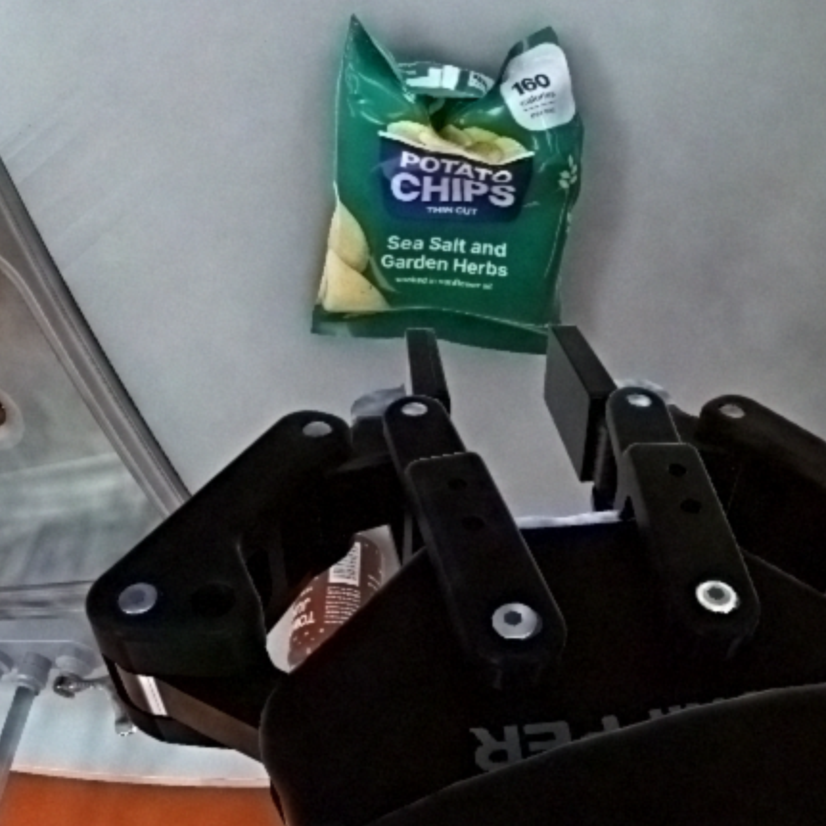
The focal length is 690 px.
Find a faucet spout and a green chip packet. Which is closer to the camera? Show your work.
Faucet spout: pixel (16, 715), depth: about 49.2 cm
Green chip packet: pixel (411, 148), depth: about 25.7 cm
Comparison: 25.7 < 49.2
Closer to the camera: green chip packet
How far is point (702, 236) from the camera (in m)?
0.32
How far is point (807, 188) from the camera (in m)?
0.30
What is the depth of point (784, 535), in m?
0.10
